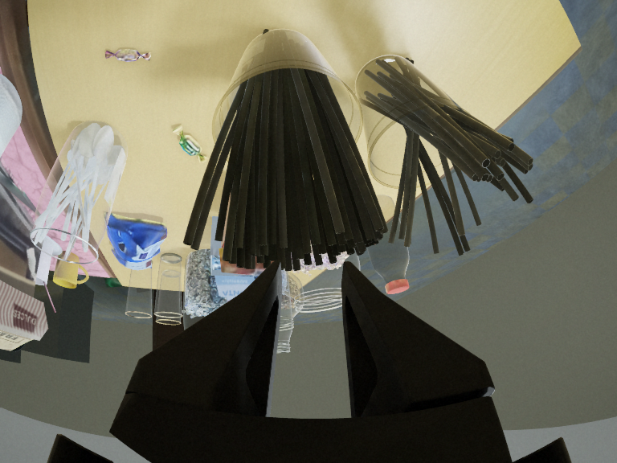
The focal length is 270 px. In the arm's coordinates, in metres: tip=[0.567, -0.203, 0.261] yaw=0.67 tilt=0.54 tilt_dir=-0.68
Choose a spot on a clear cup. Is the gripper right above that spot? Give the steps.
Clear cup: at (382, 88)
Spot straight below the gripper: (281, 43)
Offset right in the image ≈ 0.085 m
Offset up in the image ≈ -0.020 m
Image right, in the arm's axes = (cos(yaw), sin(yaw)) = (cos(0.67), sin(0.67)) = (0.784, 0.621)
Image up, in the arm's axes = (-sin(yaw), cos(yaw)) = (-0.621, 0.784)
Move = offset right × image right + offset up × image up = 0.085 × (0.784, 0.621) + (-0.020) × (-0.621, 0.784) = (0.079, 0.037) m
Goal = tip + move = (0.567, -0.203) + (0.079, 0.037) = (0.646, -0.166) m
Length of the move = √(0.079² + 0.037²) = 0.087 m
Lined up (within 0.02 m)? 0.087 ≥ 0.02, so no
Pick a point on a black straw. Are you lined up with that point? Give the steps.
Black straw: at (525, 192)
Spot straight below the gripper: (281, 43)
Offset right in the image ≈ 0.163 m
Offset up in the image ≈ -0.013 m
Image right, in the arm's axes = (cos(yaw), sin(yaw)) = (cos(0.67), sin(0.67)) = (0.784, 0.621)
Image up, in the arm's axes = (-sin(yaw), cos(yaw)) = (-0.621, 0.784)
Move = offset right × image right + offset up × image up = 0.163 × (0.784, 0.621) + (-0.013) × (-0.621, 0.784) = (0.136, 0.091) m
Goal = tip + move = (0.567, -0.203) + (0.136, 0.091) = (0.703, -0.112) m
Length of the move = √(0.136² + 0.091²) = 0.164 m
Lined up (within 0.02 m)? 0.164 ≥ 0.02, so no
